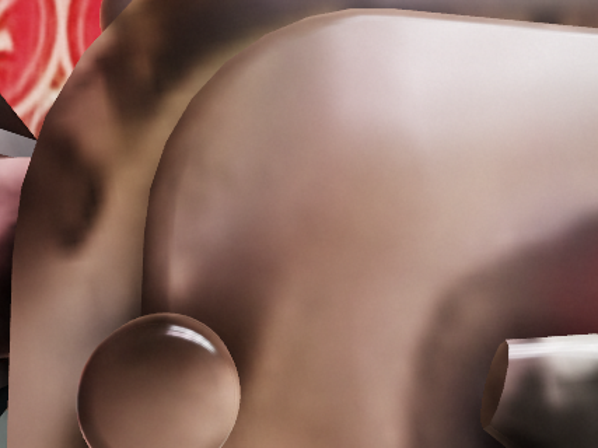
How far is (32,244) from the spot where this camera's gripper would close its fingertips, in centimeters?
4.6

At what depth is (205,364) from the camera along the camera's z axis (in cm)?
9.7

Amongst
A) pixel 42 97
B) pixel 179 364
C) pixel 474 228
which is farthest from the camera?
pixel 42 97

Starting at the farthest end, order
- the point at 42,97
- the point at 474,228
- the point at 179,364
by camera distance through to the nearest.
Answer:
the point at 42,97, the point at 474,228, the point at 179,364

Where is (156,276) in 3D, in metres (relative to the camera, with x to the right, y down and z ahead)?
(-0.029, 0.011, 0.116)

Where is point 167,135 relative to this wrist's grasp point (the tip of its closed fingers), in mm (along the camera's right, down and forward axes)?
(55, -28, -31)

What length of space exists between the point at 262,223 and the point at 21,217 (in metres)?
0.05

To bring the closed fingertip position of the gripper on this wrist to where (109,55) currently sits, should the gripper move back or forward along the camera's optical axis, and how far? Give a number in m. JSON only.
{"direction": "back", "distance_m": 0.030}

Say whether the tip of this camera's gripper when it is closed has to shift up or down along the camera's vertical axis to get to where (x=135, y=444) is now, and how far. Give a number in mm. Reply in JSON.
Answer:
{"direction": "down", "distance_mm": 28}

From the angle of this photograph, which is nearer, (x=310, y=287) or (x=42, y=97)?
(x=310, y=287)

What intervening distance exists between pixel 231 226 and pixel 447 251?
44mm

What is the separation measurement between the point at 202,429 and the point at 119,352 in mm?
19

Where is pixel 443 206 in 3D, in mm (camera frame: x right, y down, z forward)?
(30, -4, 119)

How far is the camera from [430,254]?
11.7 centimetres

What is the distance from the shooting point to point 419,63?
0.12 m

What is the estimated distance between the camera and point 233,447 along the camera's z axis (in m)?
0.11

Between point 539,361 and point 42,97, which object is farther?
point 42,97

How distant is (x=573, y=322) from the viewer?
12.1 cm

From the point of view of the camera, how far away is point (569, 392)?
0.10 m

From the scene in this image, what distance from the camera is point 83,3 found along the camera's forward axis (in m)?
0.22

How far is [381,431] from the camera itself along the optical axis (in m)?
0.11

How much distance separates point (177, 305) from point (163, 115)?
0.04 meters

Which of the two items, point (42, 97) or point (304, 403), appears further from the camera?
point (42, 97)

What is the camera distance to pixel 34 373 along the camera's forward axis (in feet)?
0.38

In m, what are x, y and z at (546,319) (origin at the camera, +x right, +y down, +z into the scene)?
(0.052, 0.020, 0.120)

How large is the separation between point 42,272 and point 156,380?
3.9 cm
